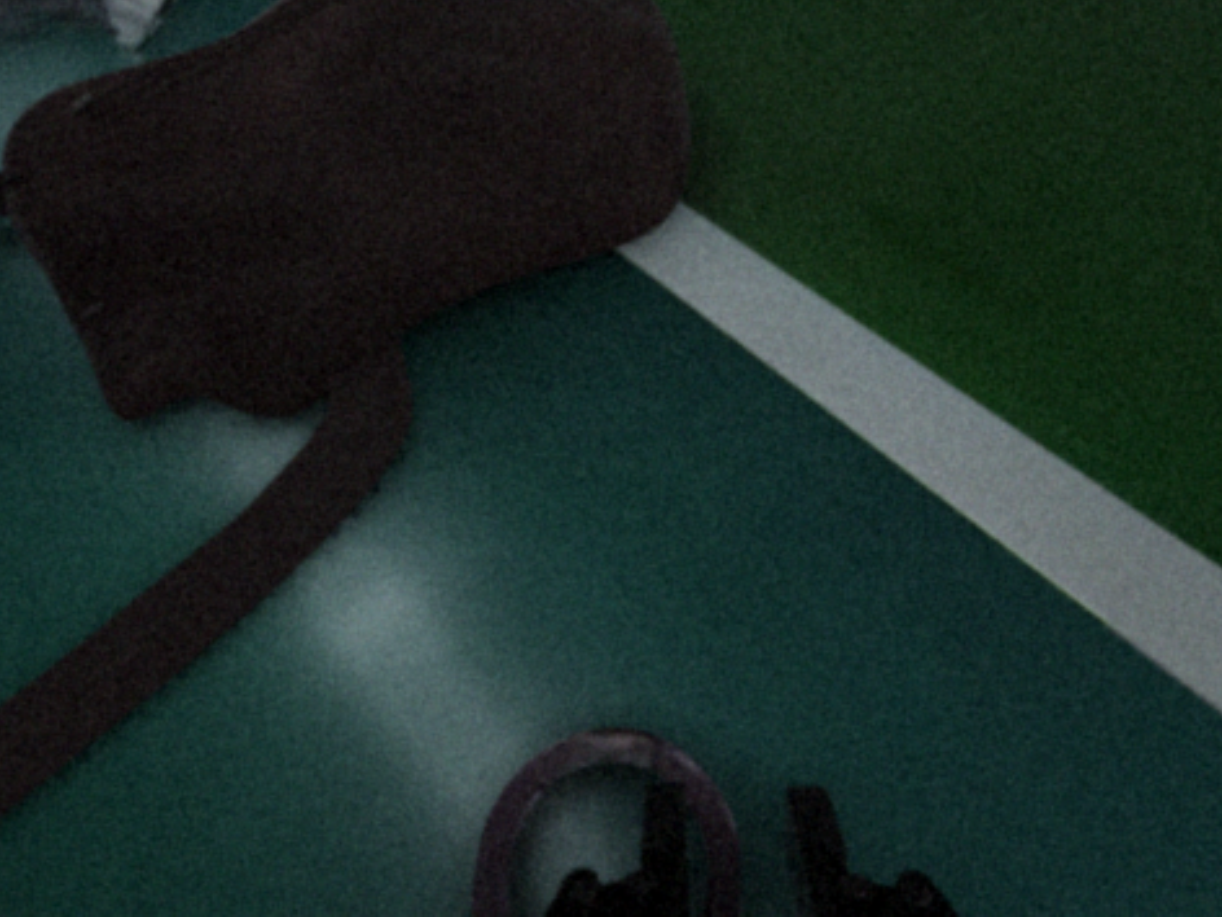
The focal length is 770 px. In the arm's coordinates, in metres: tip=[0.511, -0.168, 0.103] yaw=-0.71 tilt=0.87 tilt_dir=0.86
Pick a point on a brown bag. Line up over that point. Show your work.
Brown bag: at (304, 172)
Spot straight below the gripper: (729, 826)
Error right in the picture ≈ -0.133 m
Error up in the picture ≈ 0.177 m
Picture right, in the arm's axes = (cos(yaw), sin(yaw)) = (cos(-0.71), sin(-0.71)) = (0.758, -0.652)
Picture up, in the arm's axes = (-sin(yaw), cos(yaw)) = (0.652, 0.758)
Move = error right × picture right + error up × picture up = -0.133 × (0.758, -0.652) + 0.177 × (0.652, 0.758) = (0.015, 0.221) m
New position = tip + move = (0.511, -0.168) + (0.015, 0.221) = (0.526, 0.053) m
Length of the move = √(0.015² + 0.221²) = 0.222 m
Already lined up (within 0.02 m)? 0.222 ≥ 0.02, so no
